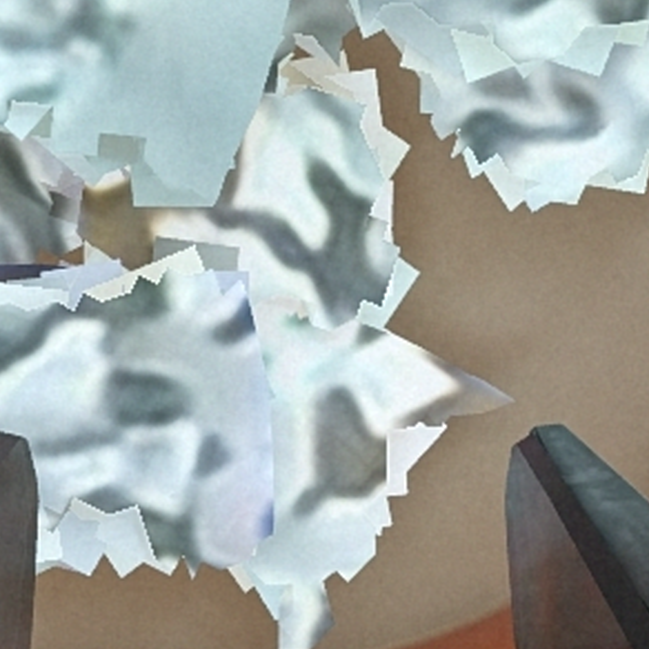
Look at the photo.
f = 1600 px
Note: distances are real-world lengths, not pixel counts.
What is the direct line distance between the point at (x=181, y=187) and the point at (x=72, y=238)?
50 mm.
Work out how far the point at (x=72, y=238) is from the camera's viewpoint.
319 mm.
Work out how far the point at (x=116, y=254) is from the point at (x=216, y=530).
59 mm.
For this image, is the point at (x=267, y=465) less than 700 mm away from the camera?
Yes.
